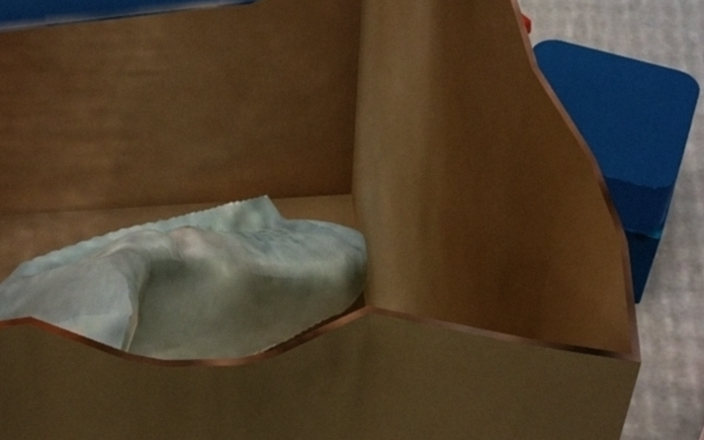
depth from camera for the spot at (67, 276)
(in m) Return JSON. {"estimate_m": 0.407}
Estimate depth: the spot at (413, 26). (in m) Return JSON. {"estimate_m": 0.347}
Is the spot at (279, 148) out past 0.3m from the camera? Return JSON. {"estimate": true}
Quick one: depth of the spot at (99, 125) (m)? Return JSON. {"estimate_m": 0.515}
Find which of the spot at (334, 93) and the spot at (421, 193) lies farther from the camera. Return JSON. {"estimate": "spot at (334, 93)"}
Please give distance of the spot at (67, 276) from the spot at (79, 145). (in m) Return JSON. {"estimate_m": 0.124}
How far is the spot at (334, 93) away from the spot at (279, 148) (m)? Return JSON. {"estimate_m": 0.034}
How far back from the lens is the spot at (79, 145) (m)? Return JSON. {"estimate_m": 0.522}
